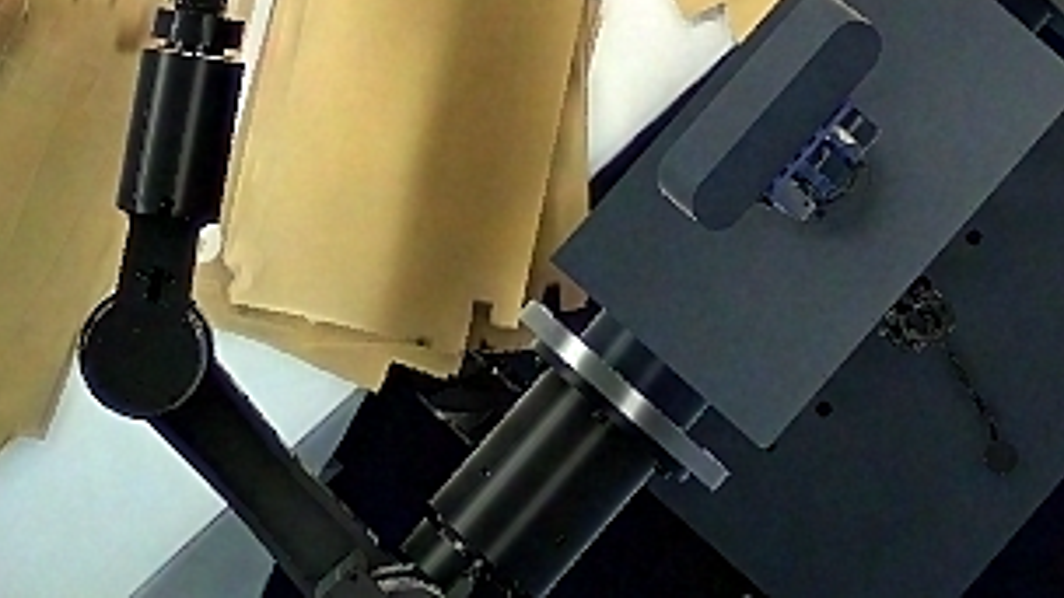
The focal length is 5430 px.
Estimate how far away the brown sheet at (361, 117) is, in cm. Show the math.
Actual span ≈ 22.1 cm
Opposite edges: (255, 95), (552, 158)
Span in pixels = √((552 - 255)² + (158 - 95)²) = 304 px
Depth = focal length × actual span / span in pixels = 5430 × 22.1 / 304 = 394.7 cm
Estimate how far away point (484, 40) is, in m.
3.963
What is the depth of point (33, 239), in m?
3.928
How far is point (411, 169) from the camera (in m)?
3.950
